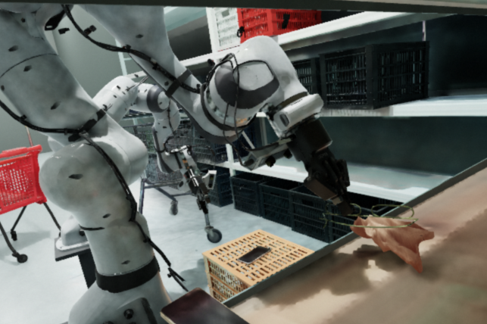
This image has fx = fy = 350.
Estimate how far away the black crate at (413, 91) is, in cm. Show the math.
Actual span ≈ 54.6 cm
Opposite edges: (321, 80), (428, 72)
Apparent span = √((428 − 321)² + (80 − 72)²) = 107 px
Distance from the camera = focal length × actual span / apparent span = 350 × 54.6 / 107 = 178.6 cm
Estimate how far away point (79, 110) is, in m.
0.60
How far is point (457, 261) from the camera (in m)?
0.62
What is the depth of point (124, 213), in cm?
62.0
